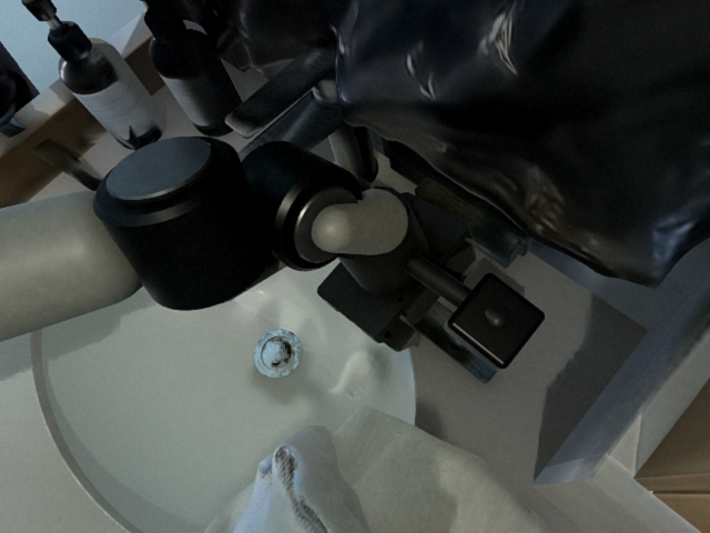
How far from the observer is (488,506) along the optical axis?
29.7 cm

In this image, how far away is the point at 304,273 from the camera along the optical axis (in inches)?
23.41

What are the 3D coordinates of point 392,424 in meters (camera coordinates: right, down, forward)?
(0.027, 0.114, 0.363)

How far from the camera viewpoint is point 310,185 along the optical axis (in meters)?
0.24

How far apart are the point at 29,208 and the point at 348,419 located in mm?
254

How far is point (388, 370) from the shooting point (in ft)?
1.66

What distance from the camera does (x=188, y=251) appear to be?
204 millimetres

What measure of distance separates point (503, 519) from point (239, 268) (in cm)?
22.0

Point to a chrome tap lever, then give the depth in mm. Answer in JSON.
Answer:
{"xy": [256, 108], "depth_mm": 355}

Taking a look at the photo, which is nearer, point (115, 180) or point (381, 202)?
point (115, 180)

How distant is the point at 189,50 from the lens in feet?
1.51

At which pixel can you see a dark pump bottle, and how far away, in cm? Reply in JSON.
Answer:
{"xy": [102, 92], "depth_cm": 48.9}

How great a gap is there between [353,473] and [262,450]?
0.754 ft

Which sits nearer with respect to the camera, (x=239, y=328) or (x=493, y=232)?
(x=493, y=232)

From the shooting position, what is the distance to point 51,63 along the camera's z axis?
2.638ft

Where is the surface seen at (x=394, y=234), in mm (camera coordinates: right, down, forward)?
(22, -18, 284)

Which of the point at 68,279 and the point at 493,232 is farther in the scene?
the point at 493,232

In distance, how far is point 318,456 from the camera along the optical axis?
271 mm

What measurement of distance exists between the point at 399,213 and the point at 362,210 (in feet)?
0.12
